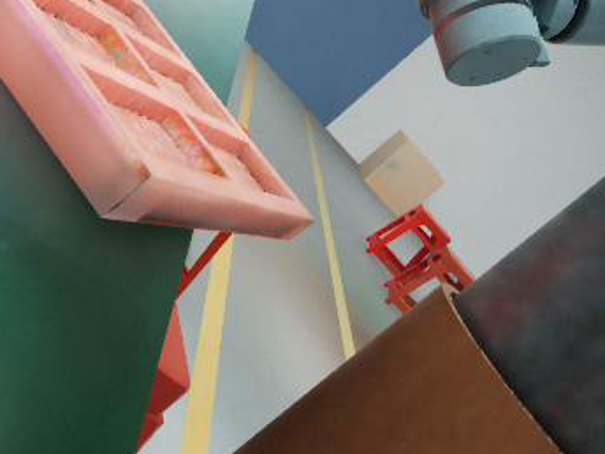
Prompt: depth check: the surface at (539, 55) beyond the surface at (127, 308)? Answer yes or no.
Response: yes

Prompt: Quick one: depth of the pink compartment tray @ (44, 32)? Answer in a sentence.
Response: It's 0.498 metres away.

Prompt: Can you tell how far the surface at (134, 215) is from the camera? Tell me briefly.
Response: 0.512 metres.

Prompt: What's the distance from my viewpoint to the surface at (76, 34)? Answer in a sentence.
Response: It's 0.630 metres away.

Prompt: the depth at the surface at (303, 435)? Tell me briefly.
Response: About 0.492 metres.

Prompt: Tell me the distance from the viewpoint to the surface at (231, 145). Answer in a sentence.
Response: It's 0.784 metres away.

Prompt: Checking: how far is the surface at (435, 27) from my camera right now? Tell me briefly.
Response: Maybe 0.688 metres.

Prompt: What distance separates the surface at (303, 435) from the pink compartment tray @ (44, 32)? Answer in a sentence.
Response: It's about 0.257 metres.

